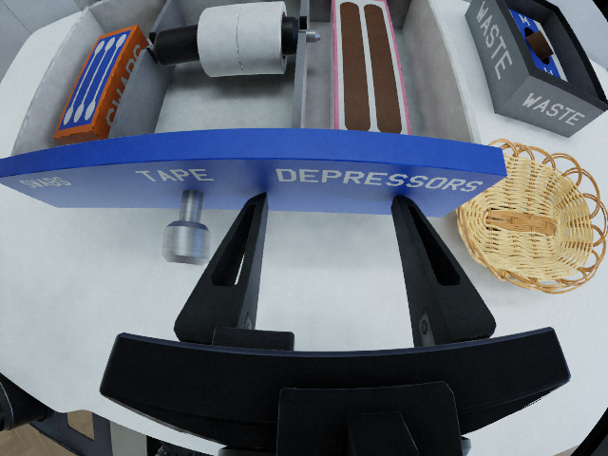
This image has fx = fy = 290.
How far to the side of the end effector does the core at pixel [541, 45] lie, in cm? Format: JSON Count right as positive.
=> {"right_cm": 24.8}
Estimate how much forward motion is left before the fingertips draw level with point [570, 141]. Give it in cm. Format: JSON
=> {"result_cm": 16.2}
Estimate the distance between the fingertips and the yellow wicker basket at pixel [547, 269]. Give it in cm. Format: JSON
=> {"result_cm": 20.7}
